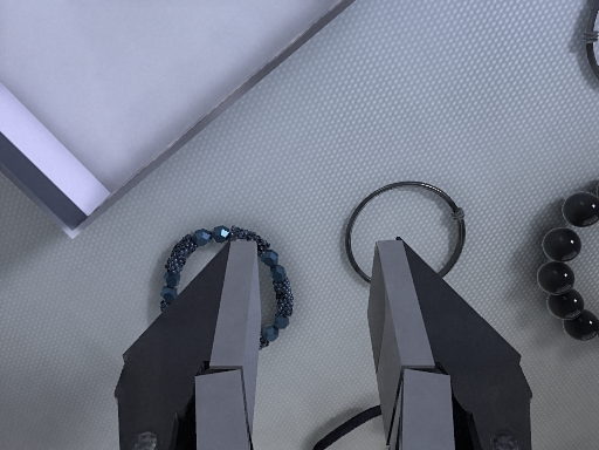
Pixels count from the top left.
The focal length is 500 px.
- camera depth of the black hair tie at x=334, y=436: 24.1 cm
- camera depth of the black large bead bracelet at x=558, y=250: 20.7 cm
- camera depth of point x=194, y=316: 10.1 cm
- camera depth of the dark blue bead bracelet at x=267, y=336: 22.3 cm
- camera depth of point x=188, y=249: 20.7 cm
